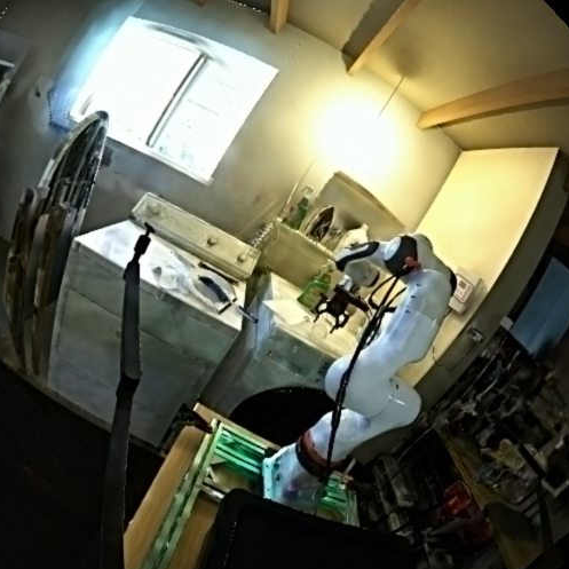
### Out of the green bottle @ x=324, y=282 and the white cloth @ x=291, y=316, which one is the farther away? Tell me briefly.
My answer is the green bottle.

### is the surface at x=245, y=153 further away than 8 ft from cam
No

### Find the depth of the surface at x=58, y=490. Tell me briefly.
The camera is 2.2 ft from the surface at x=58, y=490.

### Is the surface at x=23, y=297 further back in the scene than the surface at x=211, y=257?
No

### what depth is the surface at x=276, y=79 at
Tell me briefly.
Approximately 4.9 ft.

